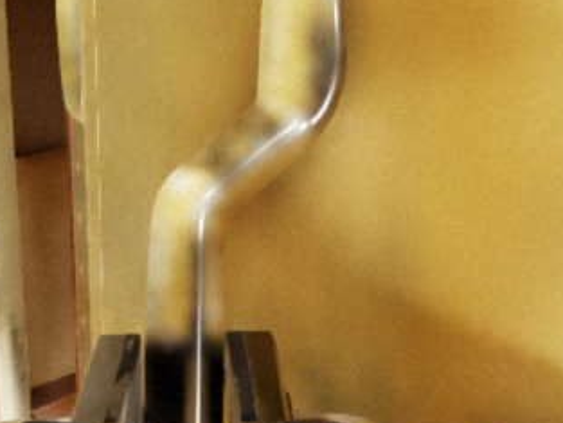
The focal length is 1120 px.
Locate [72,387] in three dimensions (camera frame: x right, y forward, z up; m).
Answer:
(-0.095, 0.503, -0.080)

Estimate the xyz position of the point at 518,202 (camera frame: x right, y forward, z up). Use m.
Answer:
(0.027, 0.129, 0.001)

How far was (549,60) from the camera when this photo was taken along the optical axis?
121 mm

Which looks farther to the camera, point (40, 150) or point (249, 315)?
point (40, 150)

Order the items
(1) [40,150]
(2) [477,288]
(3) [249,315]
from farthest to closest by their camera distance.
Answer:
(1) [40,150], (3) [249,315], (2) [477,288]

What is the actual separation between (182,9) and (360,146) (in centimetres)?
4.2

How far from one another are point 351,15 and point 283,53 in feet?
0.036

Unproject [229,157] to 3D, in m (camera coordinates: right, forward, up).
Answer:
(-0.007, 0.147, 0.007)

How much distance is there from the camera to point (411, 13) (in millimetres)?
135

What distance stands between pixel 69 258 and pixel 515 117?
0.490m

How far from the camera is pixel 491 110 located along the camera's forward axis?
129mm

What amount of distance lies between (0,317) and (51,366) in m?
0.085

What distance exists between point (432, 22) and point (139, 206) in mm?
82

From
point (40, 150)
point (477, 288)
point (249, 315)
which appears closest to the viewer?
point (477, 288)

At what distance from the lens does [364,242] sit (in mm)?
152

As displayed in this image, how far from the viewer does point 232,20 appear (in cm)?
16.3

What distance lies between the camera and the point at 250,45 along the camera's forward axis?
16.1 centimetres

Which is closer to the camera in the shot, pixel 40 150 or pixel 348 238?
pixel 348 238

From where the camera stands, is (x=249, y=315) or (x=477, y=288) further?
(x=249, y=315)

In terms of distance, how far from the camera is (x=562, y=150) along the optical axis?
123mm

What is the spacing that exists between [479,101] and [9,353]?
1.108 feet

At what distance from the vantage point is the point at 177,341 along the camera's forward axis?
15.1 centimetres

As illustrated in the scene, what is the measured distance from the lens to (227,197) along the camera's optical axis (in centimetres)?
14.5
